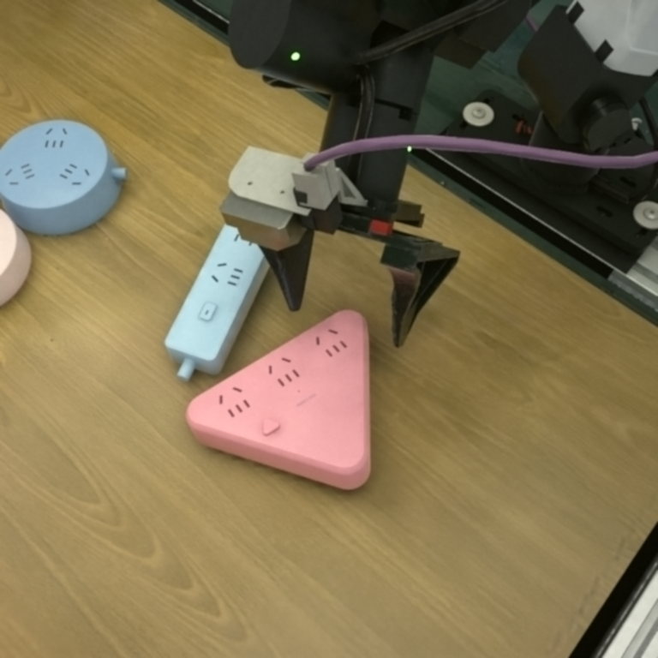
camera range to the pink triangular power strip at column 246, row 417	51.6 centimetres
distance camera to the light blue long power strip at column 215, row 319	56.3 centimetres
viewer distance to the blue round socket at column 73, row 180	61.9 centimetres
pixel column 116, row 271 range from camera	61.8 centimetres
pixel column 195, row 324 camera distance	56.1 centimetres
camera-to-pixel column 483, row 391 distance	56.7 centimetres
